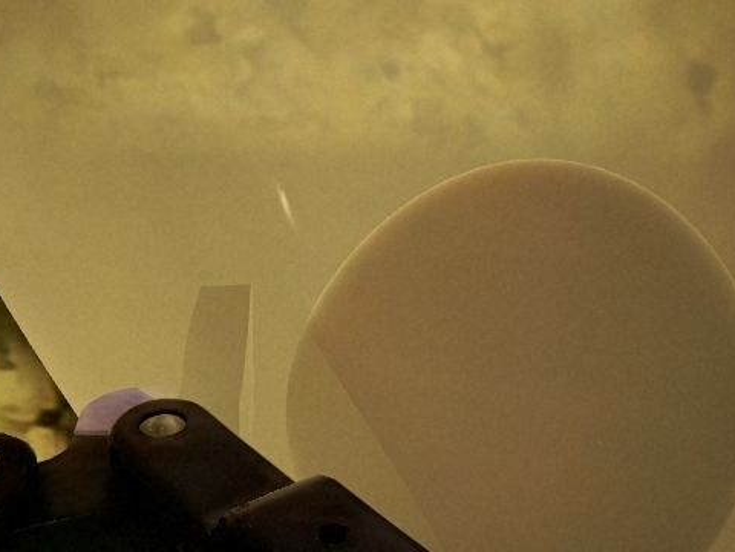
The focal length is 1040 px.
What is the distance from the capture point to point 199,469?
4.04 inches

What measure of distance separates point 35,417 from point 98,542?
7.6 centimetres

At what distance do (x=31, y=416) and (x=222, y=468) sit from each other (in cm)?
8.6

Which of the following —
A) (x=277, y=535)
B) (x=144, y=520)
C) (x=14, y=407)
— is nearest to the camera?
(x=277, y=535)

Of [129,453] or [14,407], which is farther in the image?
[14,407]

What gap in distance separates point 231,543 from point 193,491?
1.1 centimetres

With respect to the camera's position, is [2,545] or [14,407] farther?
[14,407]

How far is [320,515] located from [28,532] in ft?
0.108

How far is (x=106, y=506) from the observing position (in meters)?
0.106

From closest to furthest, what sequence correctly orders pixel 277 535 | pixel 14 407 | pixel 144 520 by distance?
pixel 277 535 → pixel 144 520 → pixel 14 407

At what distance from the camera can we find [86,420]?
0.121 metres

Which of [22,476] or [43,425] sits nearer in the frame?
[22,476]

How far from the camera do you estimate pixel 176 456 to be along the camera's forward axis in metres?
0.105

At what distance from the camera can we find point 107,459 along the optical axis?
0.115 metres

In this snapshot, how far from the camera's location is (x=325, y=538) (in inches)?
3.54

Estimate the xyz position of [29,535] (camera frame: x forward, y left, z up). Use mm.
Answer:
(104, 34, -26)

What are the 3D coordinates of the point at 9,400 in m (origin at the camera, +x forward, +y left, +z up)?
(0.176, 0.061, -0.021)

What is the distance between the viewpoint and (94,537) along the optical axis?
0.107 meters

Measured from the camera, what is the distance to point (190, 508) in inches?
3.83

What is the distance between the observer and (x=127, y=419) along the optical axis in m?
0.111

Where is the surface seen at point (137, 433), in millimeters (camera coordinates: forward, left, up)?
(109, 24, -16)
